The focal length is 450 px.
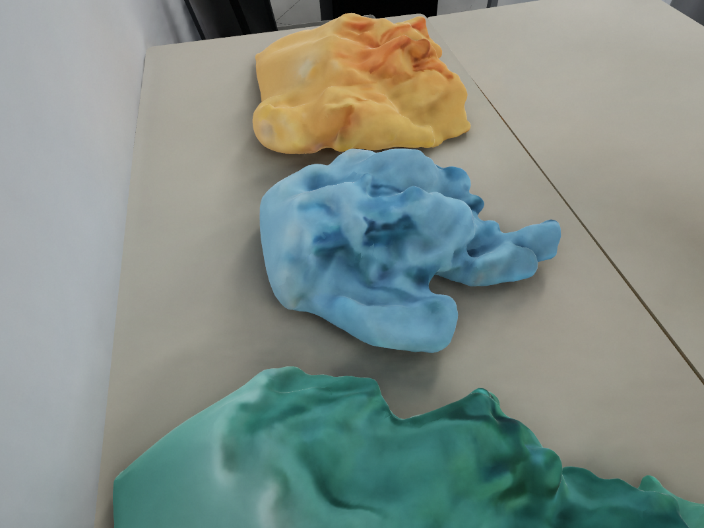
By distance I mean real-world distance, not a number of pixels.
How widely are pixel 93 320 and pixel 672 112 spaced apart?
25.83 inches

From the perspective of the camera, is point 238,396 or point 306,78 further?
point 306,78

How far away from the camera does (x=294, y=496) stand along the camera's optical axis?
220 millimetres

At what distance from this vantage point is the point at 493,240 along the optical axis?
38.4cm

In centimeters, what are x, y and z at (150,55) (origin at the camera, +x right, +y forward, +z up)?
(-29.4, 66.7, 30.4)

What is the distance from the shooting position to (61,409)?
0.905 feet

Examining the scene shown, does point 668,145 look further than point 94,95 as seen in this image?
Yes

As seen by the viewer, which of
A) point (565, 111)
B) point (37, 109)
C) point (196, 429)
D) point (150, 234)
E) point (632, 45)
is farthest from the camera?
point (632, 45)

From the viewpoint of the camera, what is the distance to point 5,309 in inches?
9.70

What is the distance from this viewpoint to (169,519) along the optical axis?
0.795 feet

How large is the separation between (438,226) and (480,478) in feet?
0.620

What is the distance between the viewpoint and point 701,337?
1.128ft

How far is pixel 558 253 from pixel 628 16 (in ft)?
1.801

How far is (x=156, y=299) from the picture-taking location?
0.390m

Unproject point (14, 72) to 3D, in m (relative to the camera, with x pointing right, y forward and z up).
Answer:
(-0.224, 0.308, 0.128)

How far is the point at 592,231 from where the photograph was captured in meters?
0.419

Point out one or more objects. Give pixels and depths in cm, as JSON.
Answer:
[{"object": "yellow cloth", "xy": [348, 82], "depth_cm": 47.9}, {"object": "light blue cloth", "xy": [335, 268], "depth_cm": 35.7}]

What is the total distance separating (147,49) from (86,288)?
1.613 ft
